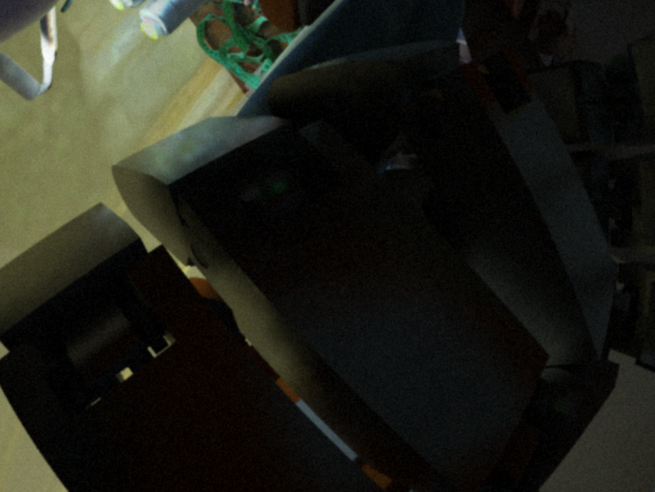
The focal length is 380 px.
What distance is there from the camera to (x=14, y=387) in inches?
1.38

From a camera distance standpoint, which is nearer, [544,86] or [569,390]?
[569,390]

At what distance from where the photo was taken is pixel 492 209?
6.2 centimetres

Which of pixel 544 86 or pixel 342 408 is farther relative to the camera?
pixel 544 86

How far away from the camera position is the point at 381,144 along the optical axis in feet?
0.235

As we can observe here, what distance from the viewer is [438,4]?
11.0 centimetres

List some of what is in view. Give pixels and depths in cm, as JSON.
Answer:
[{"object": "green tape measure", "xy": [223, 56], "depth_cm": 57.2}, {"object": "gooseneck work lamp", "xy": [26, 90], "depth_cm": 28.9}]

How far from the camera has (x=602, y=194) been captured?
110mm

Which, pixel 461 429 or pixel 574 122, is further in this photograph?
pixel 574 122

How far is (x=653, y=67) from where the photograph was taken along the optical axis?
0.075 meters

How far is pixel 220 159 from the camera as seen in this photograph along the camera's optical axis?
0.063 m

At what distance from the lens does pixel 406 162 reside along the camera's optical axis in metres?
0.584

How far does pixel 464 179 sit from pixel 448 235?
13 mm

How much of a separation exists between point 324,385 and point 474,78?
2.06 inches

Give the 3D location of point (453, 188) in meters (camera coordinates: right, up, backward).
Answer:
(0.022, 0.010, -0.065)

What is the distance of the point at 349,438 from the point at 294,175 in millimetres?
48

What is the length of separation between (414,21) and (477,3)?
195 mm

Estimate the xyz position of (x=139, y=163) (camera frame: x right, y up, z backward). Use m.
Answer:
(-0.039, 0.017, -0.070)
